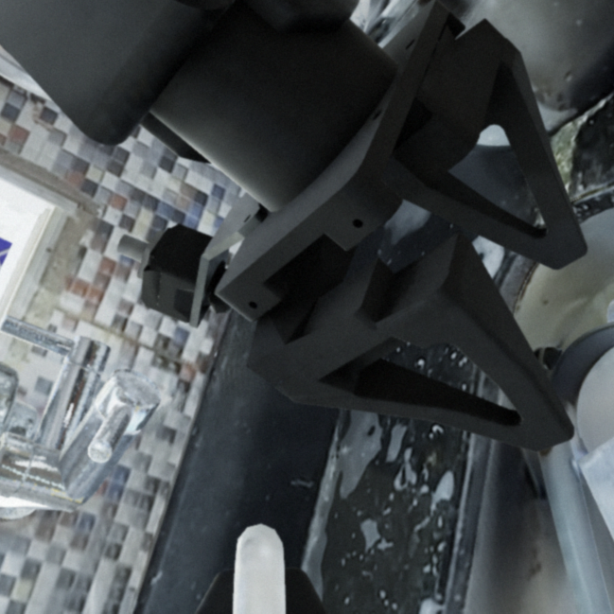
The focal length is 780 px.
Give the horizontal offset in the image from the fingertips to the chrome tap handle at pixel (x=114, y=402).
Answer:
Left: 2.6 inches
The chrome tap handle at pixel (x=114, y=402): still ahead of the fingertips after they advance 11 inches in the direction they face? Yes or no?
Answer:
No
